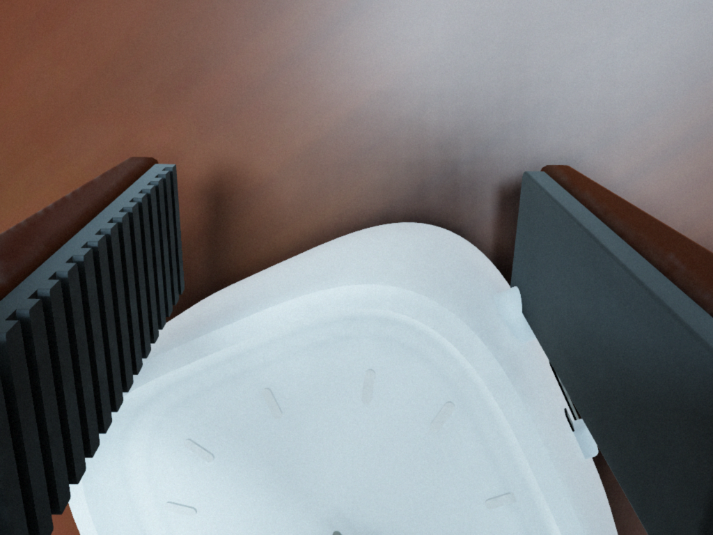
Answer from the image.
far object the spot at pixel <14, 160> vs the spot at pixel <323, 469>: The spot at pixel <14, 160>.
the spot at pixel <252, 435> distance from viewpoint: 12 cm.
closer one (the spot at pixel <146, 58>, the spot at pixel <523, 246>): The spot at pixel <523, 246>.
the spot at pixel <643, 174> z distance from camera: 13 cm.
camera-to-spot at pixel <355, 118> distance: 13 cm.
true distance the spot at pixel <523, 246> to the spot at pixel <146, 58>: 8 cm.
